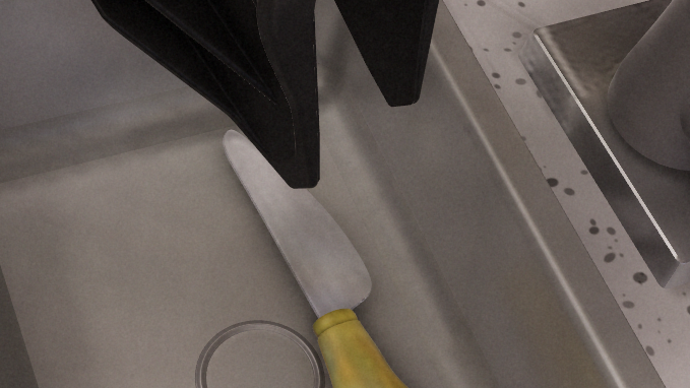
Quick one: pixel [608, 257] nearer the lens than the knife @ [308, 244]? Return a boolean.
True
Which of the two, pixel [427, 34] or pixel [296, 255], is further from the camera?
Pixel [296, 255]
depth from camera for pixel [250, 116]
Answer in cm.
Approx. 34.2 cm
